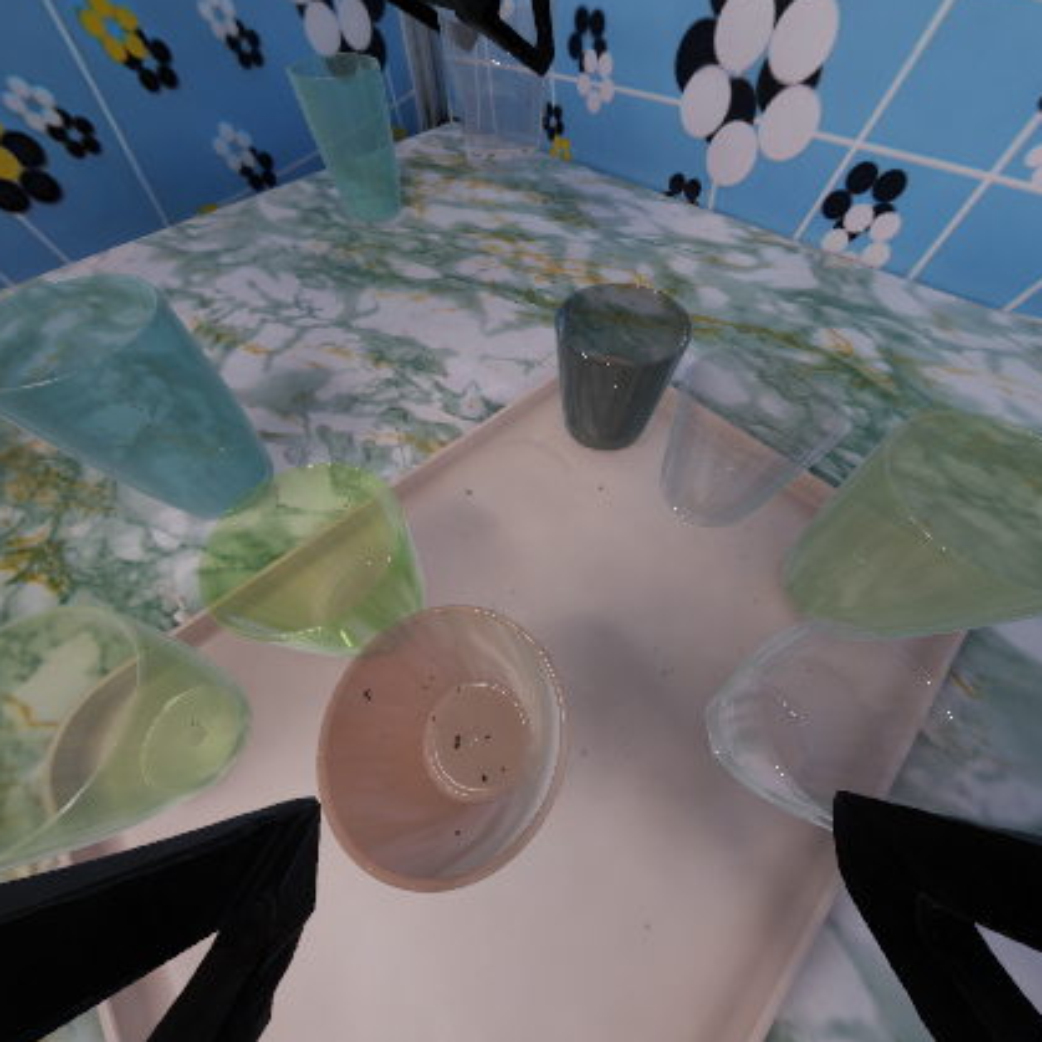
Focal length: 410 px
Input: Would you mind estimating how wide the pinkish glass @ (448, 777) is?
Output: 7.2cm
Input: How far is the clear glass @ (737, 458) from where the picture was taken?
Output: 17.9cm
